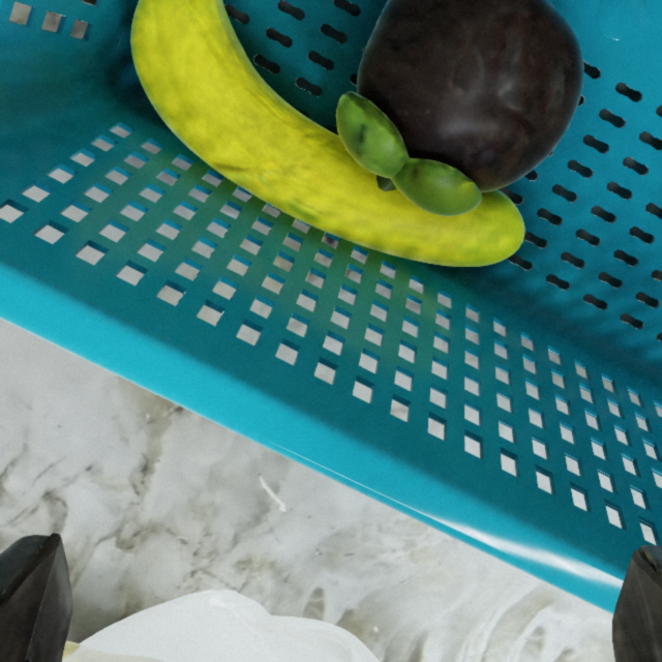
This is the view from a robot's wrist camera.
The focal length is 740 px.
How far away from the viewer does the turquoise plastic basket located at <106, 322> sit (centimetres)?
16.4 centimetres from the camera.
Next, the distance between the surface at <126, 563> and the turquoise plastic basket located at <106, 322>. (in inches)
About 7.3 inches apart.
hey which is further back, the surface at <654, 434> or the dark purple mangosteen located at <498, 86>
The surface at <654, 434>.
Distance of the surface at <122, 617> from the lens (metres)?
About 0.324 metres.
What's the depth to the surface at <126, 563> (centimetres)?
Around 31.5 centimetres.
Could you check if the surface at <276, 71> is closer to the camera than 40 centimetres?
Yes.
